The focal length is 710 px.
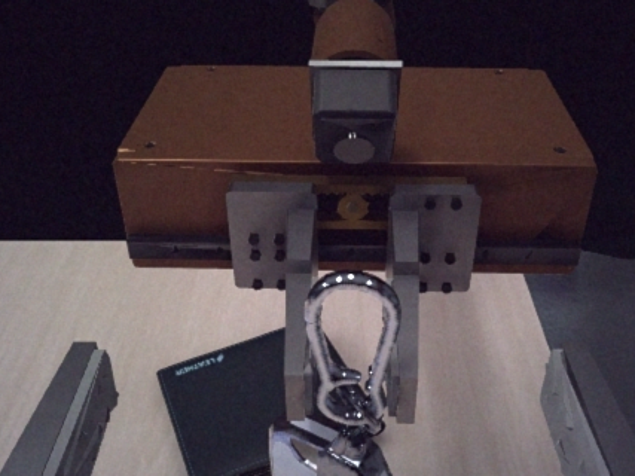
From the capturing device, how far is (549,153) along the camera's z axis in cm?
23.0

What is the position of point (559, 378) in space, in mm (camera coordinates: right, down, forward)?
(45, 26, 132)

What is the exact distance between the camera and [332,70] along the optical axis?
0.684 ft

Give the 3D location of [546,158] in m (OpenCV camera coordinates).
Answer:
(0.074, -0.026, 0.228)

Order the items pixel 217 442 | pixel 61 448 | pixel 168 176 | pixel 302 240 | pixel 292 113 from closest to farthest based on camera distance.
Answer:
1. pixel 61 448
2. pixel 302 240
3. pixel 168 176
4. pixel 292 113
5. pixel 217 442

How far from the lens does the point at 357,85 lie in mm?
205

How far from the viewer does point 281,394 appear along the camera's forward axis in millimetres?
426

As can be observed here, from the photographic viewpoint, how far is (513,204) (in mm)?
233

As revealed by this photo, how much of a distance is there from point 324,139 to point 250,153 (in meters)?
0.03

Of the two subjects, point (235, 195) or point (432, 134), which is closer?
point (235, 195)

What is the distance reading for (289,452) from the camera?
0.20 m

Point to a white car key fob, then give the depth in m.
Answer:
(336,455), 0.189 m

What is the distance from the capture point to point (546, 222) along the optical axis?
236 mm

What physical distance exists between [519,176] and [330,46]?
131mm

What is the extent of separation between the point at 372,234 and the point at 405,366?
7.8 cm

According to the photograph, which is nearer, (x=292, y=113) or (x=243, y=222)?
(x=243, y=222)

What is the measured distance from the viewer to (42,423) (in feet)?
0.40

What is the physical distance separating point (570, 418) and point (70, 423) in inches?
3.41
